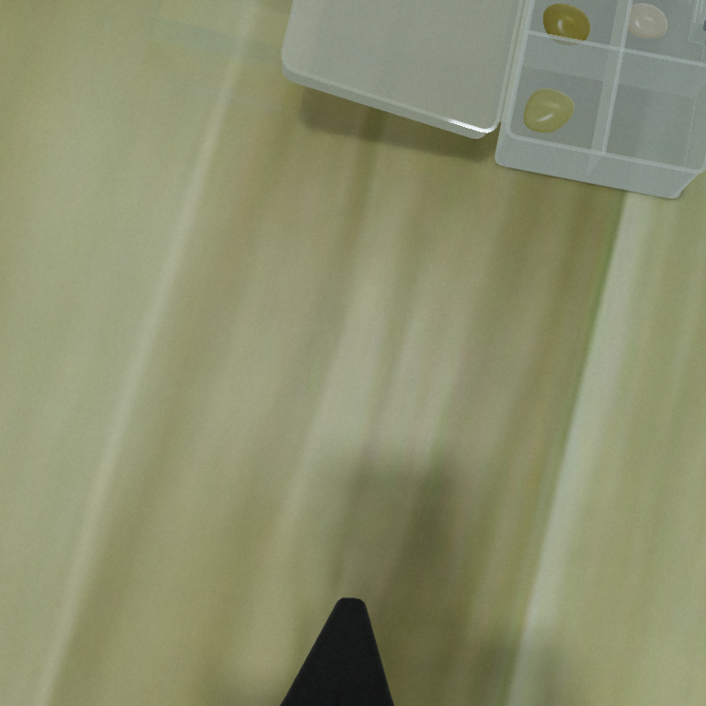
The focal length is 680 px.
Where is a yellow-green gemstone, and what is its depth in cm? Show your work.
Pixel: (544, 111)
Edge pixels: (537, 132), (558, 91)
Span in pixels = √((558 − 537)² + (132 − 91)²) = 46 px
Actual span ≈ 1.5 cm
Depth = focal length × actual span / span in pixels = 680 × 1.5 / 46 = 22.2 cm
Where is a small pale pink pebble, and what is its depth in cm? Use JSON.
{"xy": [643, 21], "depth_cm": 22.6}
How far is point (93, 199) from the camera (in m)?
0.228
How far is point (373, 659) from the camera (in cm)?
10.3
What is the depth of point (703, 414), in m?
0.218
